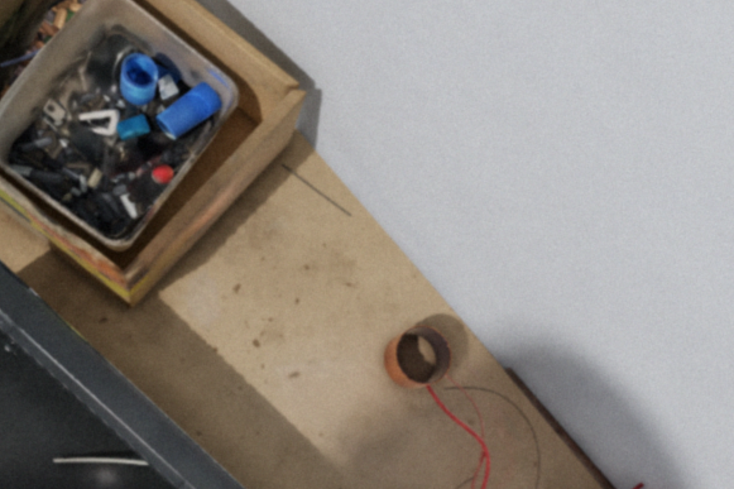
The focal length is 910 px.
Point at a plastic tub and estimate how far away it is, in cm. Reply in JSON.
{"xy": [130, 19], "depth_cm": 71.7}
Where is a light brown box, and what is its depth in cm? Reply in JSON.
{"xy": [214, 169], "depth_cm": 77.5}
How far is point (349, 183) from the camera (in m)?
0.815
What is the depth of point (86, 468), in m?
0.719
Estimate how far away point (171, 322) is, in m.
0.759
